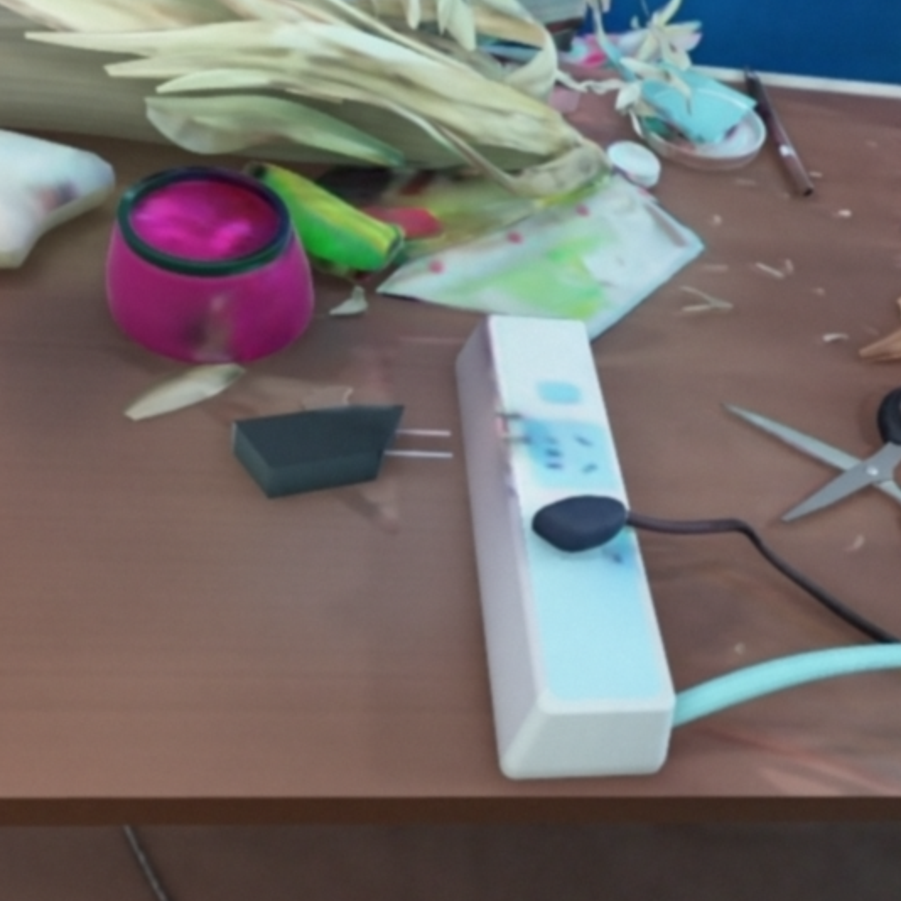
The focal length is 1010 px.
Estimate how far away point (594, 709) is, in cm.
32.4
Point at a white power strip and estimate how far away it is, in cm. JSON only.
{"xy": [569, 719], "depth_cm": 32.4}
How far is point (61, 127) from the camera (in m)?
0.525
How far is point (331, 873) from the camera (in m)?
1.000
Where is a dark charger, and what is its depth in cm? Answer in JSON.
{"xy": [299, 451], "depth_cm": 39.7}
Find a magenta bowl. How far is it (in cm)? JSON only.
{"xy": [208, 250], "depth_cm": 42.8}
